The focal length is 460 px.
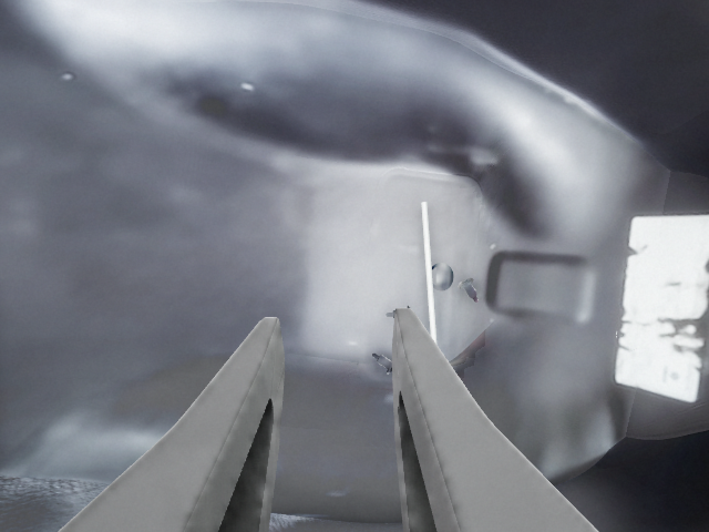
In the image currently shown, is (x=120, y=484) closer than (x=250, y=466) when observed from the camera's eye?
Yes

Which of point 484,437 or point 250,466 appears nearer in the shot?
point 484,437

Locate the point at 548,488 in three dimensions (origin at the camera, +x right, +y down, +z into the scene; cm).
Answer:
(1.9, 2.2, 4.5)

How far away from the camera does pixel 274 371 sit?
0.084m

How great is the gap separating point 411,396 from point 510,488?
22 mm

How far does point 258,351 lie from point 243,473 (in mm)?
22

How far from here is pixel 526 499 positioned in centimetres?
4.4

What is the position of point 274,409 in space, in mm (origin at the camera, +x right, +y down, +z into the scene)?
(-15, 26, 84)

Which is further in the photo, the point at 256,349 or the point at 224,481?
the point at 256,349

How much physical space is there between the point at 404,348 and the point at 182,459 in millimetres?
35

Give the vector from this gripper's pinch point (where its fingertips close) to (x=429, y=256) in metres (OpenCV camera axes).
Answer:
(0.055, -0.020, 0.227)

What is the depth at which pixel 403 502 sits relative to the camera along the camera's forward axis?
0.256 ft

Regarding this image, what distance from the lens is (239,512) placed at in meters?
0.076

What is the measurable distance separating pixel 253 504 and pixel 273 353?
0.025 m

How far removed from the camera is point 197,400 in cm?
6.3

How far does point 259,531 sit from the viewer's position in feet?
0.248

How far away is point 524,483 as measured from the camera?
0.150 feet

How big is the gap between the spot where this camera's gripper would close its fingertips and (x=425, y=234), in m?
0.235

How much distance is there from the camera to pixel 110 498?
4.7 cm

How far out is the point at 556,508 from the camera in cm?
4.3

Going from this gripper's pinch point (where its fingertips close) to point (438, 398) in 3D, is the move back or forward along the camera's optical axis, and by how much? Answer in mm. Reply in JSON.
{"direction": "back", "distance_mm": 33}

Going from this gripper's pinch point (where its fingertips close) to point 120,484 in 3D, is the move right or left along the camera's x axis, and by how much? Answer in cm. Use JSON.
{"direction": "left", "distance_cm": 2.1}

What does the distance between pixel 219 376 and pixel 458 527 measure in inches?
1.59

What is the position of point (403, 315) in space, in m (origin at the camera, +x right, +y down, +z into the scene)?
(0.009, 0.009, 0.082)
